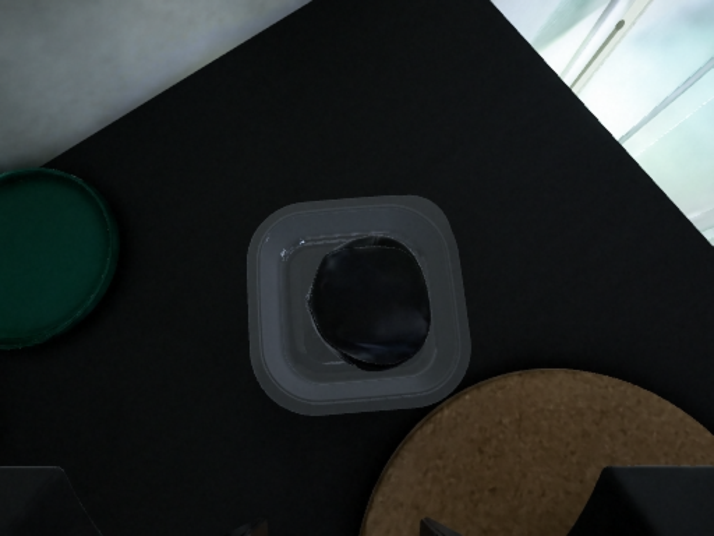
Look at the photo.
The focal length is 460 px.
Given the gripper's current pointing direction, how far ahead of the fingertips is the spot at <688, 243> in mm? 111 millimetres
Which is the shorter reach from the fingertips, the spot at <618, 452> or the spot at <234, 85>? The spot at <618, 452>
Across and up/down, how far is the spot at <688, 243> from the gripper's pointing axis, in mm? 170 millimetres right, then 56 millimetres up
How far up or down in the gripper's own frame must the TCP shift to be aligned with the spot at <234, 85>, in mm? 129 millimetres up
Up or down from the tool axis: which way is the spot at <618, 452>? Down
